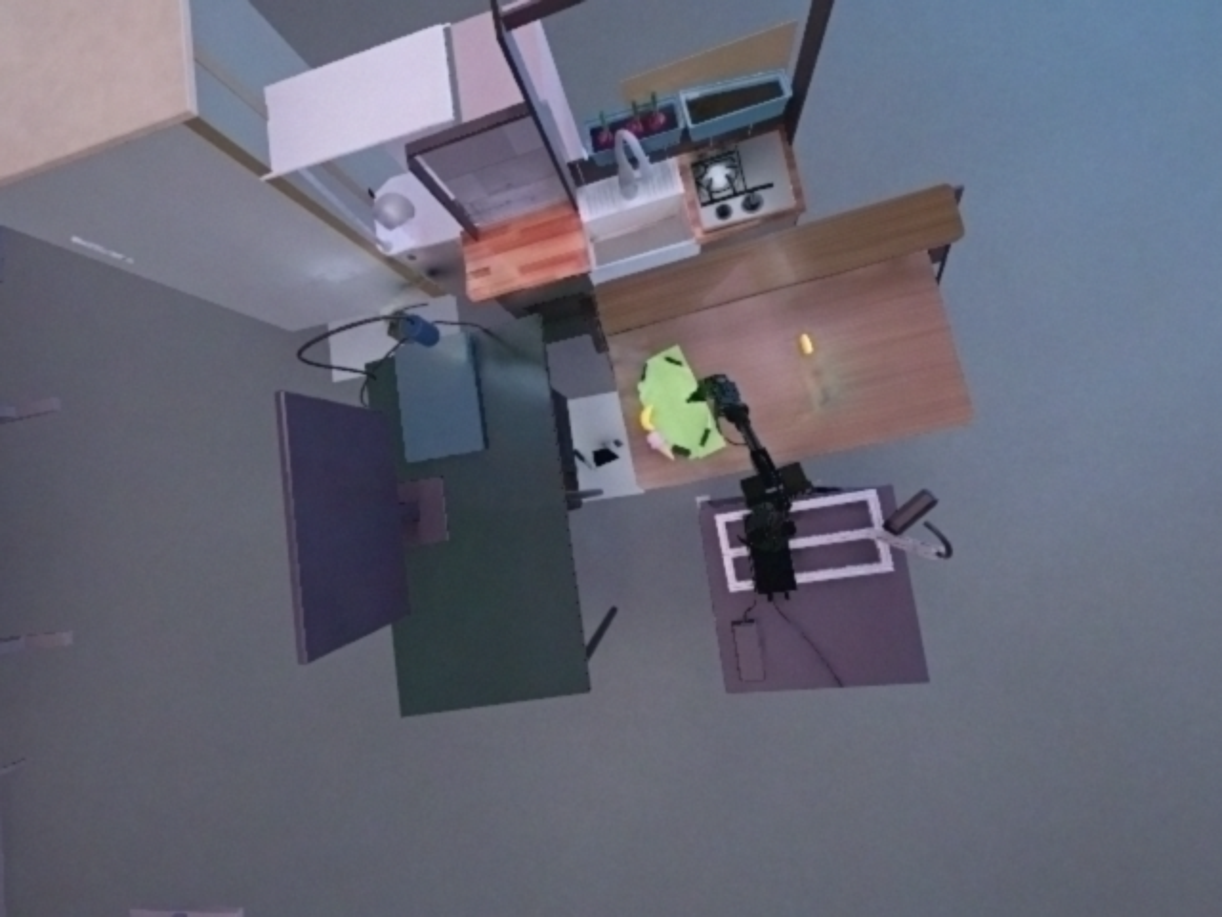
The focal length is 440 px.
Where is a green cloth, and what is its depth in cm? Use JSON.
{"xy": [684, 432], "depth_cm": 111.6}
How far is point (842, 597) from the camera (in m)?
1.067
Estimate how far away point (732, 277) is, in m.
0.989
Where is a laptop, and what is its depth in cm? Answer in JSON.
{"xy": [447, 390], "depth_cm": 130.8}
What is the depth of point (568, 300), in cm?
156.4
